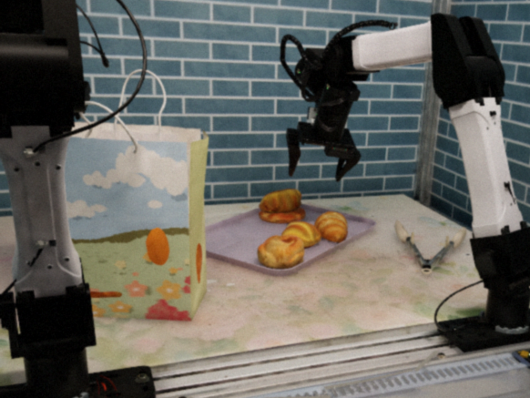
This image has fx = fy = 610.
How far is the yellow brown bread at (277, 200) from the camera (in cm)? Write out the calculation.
Actual size ≈ 8.6 cm
Edges: (261, 200), (300, 200)
Size in pixels = 300 − 261 = 39 px
Depth = focal length × actual size / size in pixels = 610 × 8.6 / 39 = 134.5 cm
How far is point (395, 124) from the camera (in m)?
1.616
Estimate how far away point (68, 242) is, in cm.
60.7
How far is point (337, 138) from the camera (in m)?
1.128
